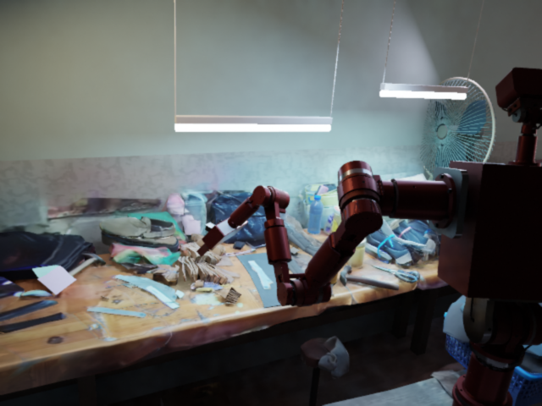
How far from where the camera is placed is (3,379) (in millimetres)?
1128

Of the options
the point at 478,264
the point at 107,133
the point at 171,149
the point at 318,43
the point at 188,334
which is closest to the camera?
the point at 478,264

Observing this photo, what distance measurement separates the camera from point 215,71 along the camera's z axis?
1.828 meters

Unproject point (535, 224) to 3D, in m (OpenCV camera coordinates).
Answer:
(0.580, 0.047, 0.974)

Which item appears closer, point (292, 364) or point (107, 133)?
point (107, 133)

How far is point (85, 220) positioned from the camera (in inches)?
70.70

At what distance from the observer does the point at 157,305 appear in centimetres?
142.7

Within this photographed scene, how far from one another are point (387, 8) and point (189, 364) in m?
1.920

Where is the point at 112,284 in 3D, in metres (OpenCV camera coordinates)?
(-0.547, 0.282, 1.530)

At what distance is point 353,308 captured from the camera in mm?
2365

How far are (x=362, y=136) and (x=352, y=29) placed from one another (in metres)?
0.518

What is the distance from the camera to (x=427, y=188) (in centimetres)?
100.1

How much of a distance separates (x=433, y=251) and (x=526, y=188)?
0.928 m

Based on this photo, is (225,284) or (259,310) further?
(225,284)

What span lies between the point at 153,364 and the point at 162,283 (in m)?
0.590

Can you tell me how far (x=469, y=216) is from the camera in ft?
3.268

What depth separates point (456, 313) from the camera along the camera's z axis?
1.620 meters
